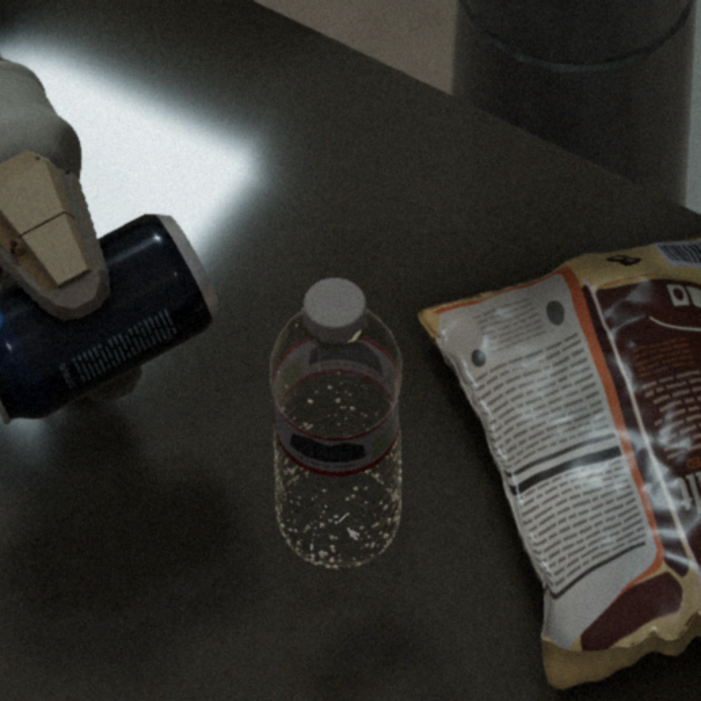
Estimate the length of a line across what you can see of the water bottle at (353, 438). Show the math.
Real size ≈ 6.3 cm
Edges: (274, 438), (401, 439)
Apparent size = √((401 − 274)² + (439 − 438)²) = 127 px
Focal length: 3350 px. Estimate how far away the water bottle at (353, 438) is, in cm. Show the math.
Depth = focal length × real size / apparent size = 3350 × 6.3 / 127 = 166.2 cm
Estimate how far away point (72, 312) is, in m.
1.619
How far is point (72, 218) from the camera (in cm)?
164.2
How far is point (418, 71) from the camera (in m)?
2.951
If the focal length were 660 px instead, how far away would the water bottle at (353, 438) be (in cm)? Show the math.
Depth = focal length × real size / apparent size = 660 × 6.3 / 127 = 32.7 cm
